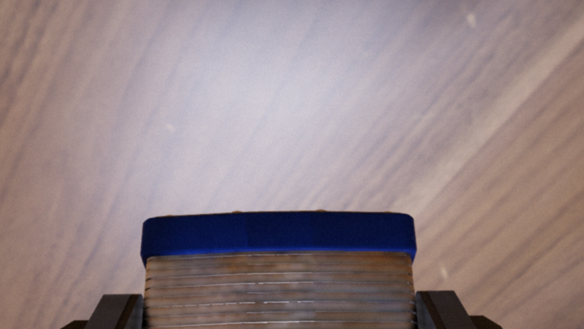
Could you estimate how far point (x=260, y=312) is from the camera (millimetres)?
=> Its depth is about 144mm.
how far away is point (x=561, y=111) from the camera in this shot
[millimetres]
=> Approximately 230mm.
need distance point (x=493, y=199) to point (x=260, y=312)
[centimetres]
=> ~12.5cm
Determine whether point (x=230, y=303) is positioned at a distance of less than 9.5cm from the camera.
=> No
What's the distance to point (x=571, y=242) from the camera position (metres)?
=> Roughly 0.255m.
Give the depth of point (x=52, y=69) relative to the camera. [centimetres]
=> Depth: 24.0cm.
